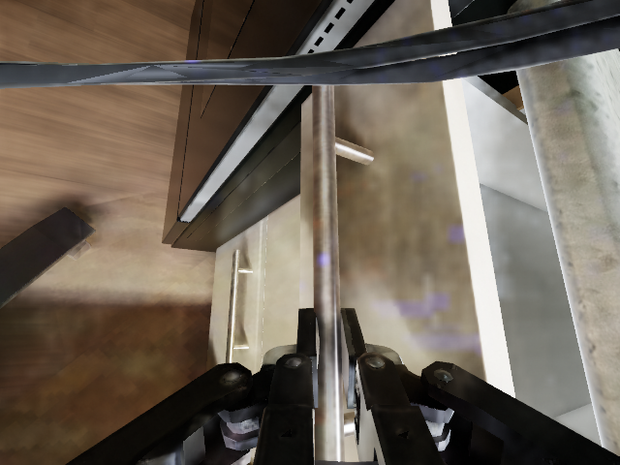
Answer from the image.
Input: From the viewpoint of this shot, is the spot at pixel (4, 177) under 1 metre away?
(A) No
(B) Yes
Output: (B) Yes
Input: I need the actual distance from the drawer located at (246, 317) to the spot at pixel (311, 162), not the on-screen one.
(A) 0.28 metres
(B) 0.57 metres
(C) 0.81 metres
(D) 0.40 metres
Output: (D) 0.40 metres
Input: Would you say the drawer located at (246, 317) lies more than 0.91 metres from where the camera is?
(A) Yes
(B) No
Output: (B) No
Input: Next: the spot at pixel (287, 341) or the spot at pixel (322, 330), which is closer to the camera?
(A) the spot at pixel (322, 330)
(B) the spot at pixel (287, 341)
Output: (A) the spot at pixel (322, 330)
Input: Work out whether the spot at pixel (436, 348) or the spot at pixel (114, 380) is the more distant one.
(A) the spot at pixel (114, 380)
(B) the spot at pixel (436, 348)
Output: (A) the spot at pixel (114, 380)
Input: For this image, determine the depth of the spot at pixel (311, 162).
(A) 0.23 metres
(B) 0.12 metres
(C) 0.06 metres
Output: (A) 0.23 metres
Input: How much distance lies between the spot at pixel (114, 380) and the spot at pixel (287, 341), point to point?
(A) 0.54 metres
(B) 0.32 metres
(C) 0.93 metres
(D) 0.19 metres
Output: (A) 0.54 metres
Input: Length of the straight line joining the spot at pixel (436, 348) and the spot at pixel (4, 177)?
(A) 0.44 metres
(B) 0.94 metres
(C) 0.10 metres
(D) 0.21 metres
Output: (B) 0.94 metres
